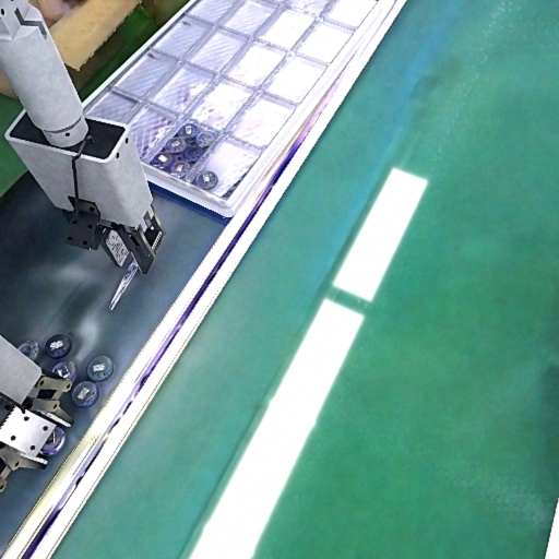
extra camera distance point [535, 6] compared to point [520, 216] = 20.7 centimetres
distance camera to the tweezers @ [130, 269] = 59.1 centimetres
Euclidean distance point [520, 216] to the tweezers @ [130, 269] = 49.0 centimetres
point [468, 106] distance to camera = 72.6 centimetres
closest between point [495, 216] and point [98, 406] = point [98, 406]
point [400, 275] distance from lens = 59.2 centimetres
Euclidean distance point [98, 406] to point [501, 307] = 45.9 centimetres
